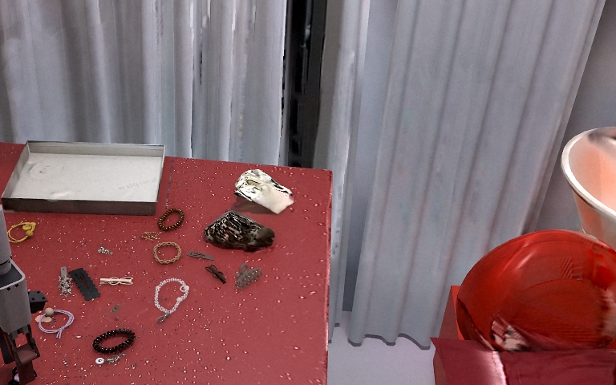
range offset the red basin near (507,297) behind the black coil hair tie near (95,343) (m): 0.36
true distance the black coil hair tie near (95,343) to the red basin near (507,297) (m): 0.83
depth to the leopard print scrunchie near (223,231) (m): 1.43
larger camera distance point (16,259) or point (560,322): point (560,322)
